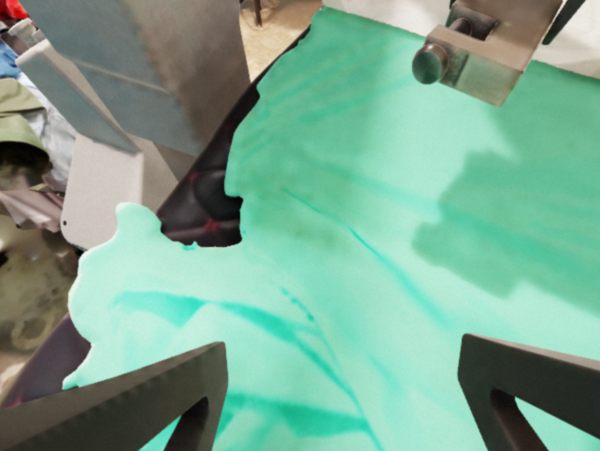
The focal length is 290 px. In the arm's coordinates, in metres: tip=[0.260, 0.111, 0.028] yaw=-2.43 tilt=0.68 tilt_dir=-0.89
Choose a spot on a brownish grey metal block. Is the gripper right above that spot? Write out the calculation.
Brownish grey metal block: pixel (504, 45)
Going straight down, the gripper lands at: (329, 370)
Gap right in the image ≈ 0.079 m
Gap up in the image ≈ 0.134 m
Image right, in the arm's axes = (cos(yaw), sin(yaw)) = (cos(-2.43), sin(-2.43)) = (-0.757, -0.653)
Image up, in the arm's axes = (-sin(yaw), cos(yaw)) = (0.653, -0.757)
Move = gap right · image right + gap up · image up = 0.079 · (-0.757, -0.653) + 0.134 · (0.653, -0.757) = (0.028, -0.153) m
New position = tip + move = (0.260, 0.111) + (0.028, -0.153) = (0.288, -0.042) m
Length of the move = √(0.028² + (-0.153)²) = 0.156 m
Lined up (within 0.02 m)? 0.156 ≥ 0.02, so no
